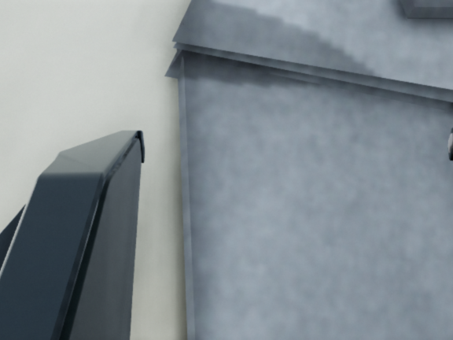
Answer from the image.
Would the hand remain short of the spot at pixel (374, 134) following a 1cm forward move along its axis?
Answer: yes
pointing line of jaws within 4.4cm of the spot at pixel (374, 134)
Answer: yes
